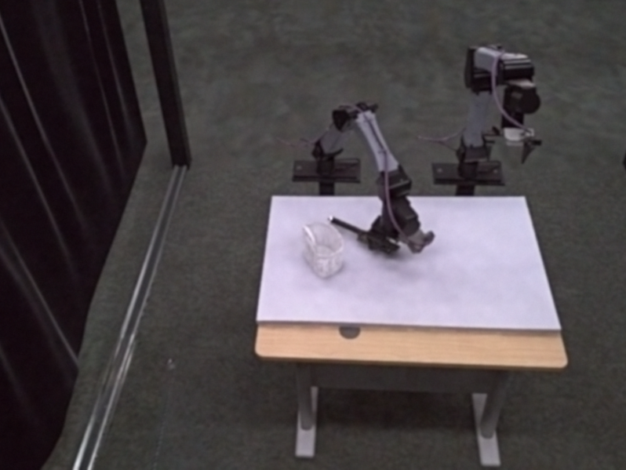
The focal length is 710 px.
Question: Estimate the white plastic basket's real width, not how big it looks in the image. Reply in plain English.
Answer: That'd be about 0.11 metres.

